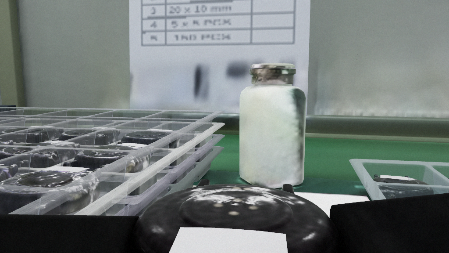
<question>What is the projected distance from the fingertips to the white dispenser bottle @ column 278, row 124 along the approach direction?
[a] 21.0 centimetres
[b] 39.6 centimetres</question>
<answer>a</answer>
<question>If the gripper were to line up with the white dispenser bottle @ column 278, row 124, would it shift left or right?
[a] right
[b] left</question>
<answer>a</answer>
